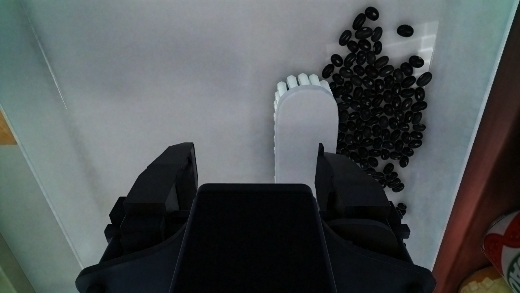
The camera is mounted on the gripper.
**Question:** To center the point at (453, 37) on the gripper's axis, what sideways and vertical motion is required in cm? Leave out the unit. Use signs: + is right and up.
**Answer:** (+10.6, +4.3)

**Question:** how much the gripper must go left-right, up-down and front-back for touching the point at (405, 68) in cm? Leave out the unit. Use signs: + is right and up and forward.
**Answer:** (+8.5, +2.5, +6.4)

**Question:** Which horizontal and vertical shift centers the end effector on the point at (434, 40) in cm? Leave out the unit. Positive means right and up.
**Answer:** (+10.0, +3.9)

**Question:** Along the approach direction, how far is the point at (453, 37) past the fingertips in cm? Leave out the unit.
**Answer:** 6.3

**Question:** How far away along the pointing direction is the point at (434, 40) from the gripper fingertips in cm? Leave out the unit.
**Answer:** 6.9

